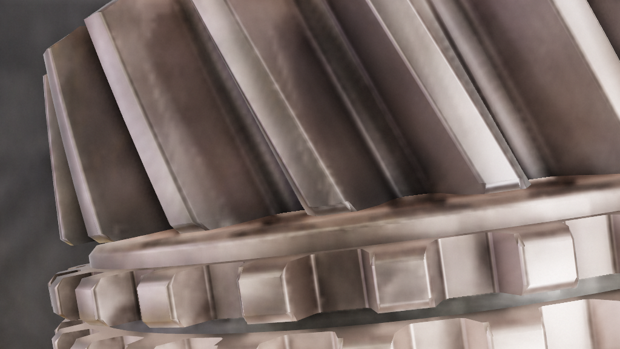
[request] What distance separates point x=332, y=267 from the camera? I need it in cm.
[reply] It's 3.5 centimetres away.
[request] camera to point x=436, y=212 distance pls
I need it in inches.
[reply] 1.4 inches or so.
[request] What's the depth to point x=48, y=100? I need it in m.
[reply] Estimated at 0.053 metres.
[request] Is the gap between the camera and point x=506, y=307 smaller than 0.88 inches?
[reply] No
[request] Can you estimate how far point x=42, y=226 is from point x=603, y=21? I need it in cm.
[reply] That's roughly 7.9 centimetres.
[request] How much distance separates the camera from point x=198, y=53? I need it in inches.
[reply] That's 1.6 inches.
